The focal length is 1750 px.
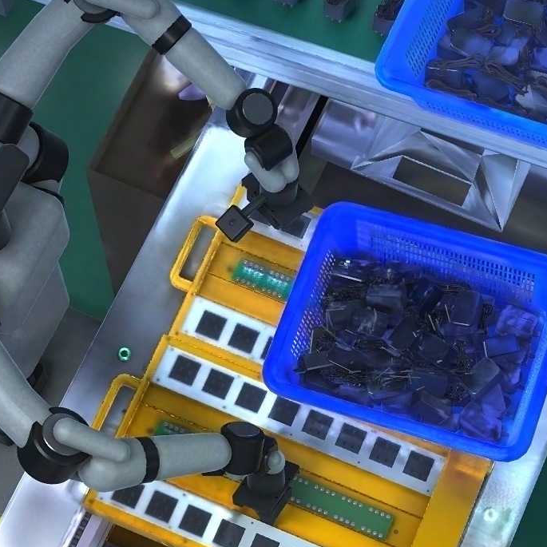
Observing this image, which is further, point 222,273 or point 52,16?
point 222,273

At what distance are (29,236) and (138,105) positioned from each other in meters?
0.742

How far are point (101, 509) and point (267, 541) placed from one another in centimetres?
26.3

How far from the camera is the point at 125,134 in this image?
3.165 m

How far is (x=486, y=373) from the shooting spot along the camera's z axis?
8.768ft

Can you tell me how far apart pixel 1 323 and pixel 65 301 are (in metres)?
0.340

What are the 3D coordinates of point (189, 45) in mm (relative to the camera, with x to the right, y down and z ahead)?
(-120, -326, 2499)

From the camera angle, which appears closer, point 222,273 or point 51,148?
point 51,148

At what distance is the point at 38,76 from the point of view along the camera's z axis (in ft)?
8.109

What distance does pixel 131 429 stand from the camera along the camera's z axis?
9.070 feet

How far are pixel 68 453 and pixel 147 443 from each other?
0.123 meters

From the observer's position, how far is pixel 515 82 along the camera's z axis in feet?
8.518

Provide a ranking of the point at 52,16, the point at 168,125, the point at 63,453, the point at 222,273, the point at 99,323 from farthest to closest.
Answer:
the point at 99,323 → the point at 168,125 → the point at 222,273 → the point at 52,16 → the point at 63,453

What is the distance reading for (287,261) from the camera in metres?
2.871

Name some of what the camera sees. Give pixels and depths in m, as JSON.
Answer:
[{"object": "blue basket", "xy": [497, 354], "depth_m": 2.701}]

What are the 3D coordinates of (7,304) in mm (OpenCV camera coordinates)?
(-375, 44, 2473)

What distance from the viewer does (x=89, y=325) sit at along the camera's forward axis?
346.7cm

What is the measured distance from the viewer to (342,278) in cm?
276.3
